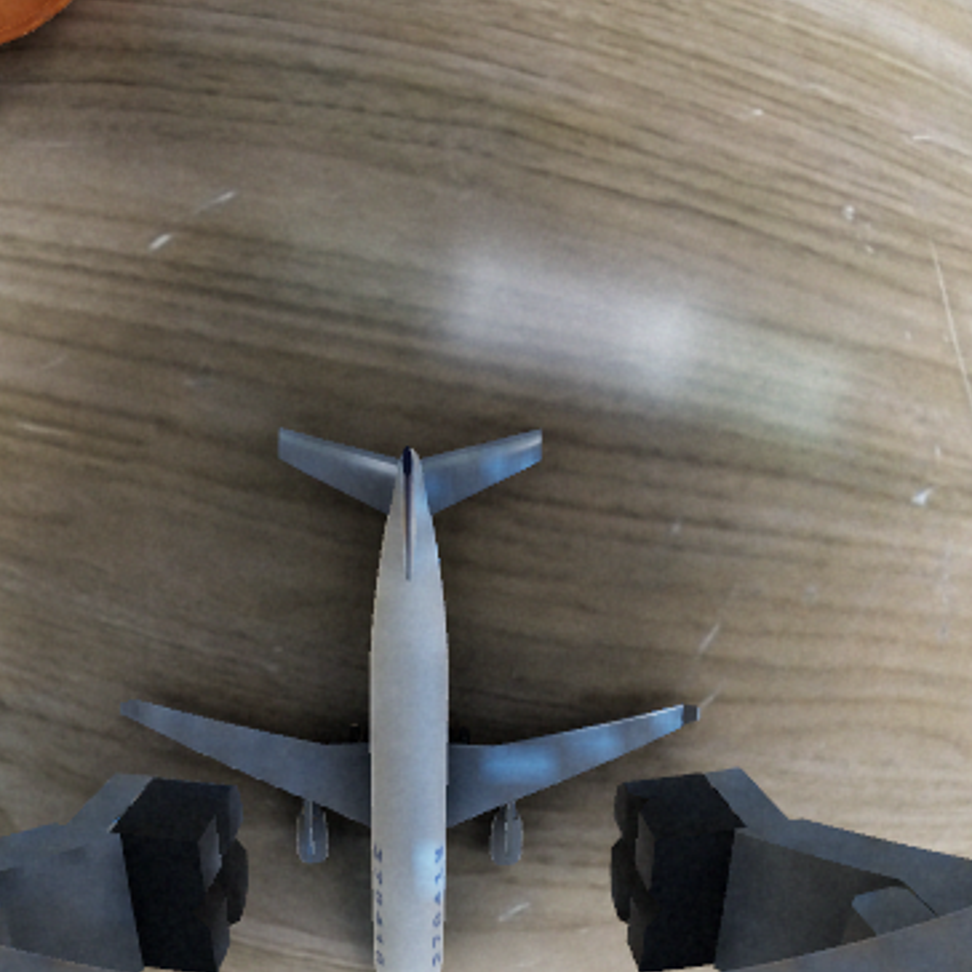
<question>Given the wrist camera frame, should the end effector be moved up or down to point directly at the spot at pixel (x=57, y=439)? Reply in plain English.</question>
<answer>Going by the hand-eye camera, the hand must shift toward the spot at pixel (x=57, y=439) up.</answer>
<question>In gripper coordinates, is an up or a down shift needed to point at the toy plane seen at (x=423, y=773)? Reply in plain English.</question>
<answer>To aim directly at the toy plane seen at (x=423, y=773), the end effector must shift, in its own frame, down.</answer>
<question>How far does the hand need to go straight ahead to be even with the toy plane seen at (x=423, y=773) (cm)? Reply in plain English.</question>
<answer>The fingertips would come level with the toy plane seen at (x=423, y=773) after a forward move of 5.8 cm.</answer>
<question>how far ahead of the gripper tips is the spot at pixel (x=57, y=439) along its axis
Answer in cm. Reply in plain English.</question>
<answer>The along-axis distance from the fingertips to the spot at pixel (x=57, y=439) works out to 8.3 cm.</answer>
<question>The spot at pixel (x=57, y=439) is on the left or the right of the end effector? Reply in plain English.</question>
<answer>Relative to the end effector, the spot at pixel (x=57, y=439) falls on the left.</answer>
